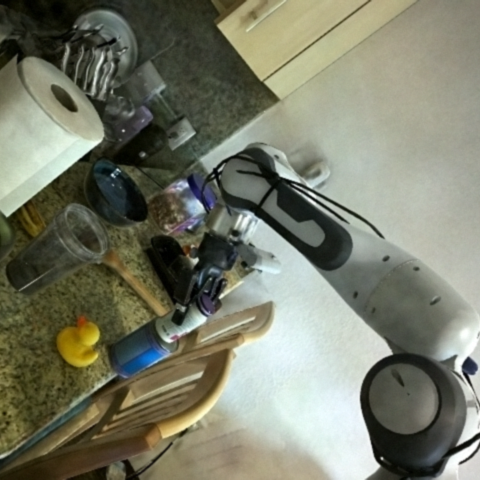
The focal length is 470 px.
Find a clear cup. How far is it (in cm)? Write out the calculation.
Location: (32, 274)
Edges: (24, 294), (98, 217)
Size in pixels = √((98 − 24)² + (294 − 217)²) = 107 px
Physical size ≈ 17.7 cm
Distance = focal length × physical size / size in pixels = 470 × 17.7 / 107 = 77.7 cm
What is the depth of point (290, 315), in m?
1.73
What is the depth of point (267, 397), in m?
1.78
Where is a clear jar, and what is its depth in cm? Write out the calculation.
Location: (163, 211)
Edges: (154, 222), (194, 195)
Size in pixels = √((194 − 154)² + (222 − 195)²) = 48 px
Physical size ≈ 14.7 cm
Distance = focal length × physical size / size in pixels = 470 × 14.7 / 48 = 143.9 cm
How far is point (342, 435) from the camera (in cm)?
172.1
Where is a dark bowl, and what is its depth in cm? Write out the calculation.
Location: (111, 187)
Edges: (89, 171), (140, 222)
Size in pixels = √((140 − 89)² + (222 − 171)²) = 72 px
Physical size ≈ 17.7 cm
Distance = focal length × physical size / size in pixels = 470 × 17.7 / 72 = 115.5 cm
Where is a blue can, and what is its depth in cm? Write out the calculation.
Location: (141, 354)
Edges: (132, 332), (152, 364)
Size in pixels = √((152 − 132)² + (364 − 332)²) = 38 px
Physical size ≈ 7.1 cm
Distance = focal length × physical size / size in pixels = 470 × 7.1 / 38 = 87.8 cm
